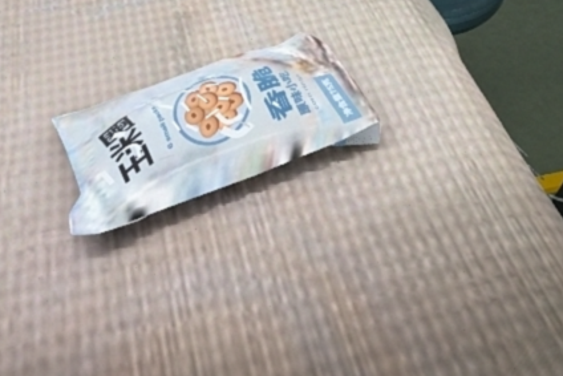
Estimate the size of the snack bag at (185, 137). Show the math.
Physical size ≈ 17.8 cm
Edges: (74, 173), (355, 82)
Size in pixels = √((355 - 74)² + (173 - 82)²) = 295 px
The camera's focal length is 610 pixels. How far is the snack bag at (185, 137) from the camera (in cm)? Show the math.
Distance from the camera = focal length · physical size / size in pixels = 610 · 17.8 / 295 = 36.8 cm
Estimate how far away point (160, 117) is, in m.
0.35
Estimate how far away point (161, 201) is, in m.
0.33
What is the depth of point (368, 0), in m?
0.47
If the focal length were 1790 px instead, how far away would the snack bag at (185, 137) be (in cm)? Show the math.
Distance from the camera = focal length · physical size / size in pixels = 1790 · 17.8 / 295 = 108.0 cm
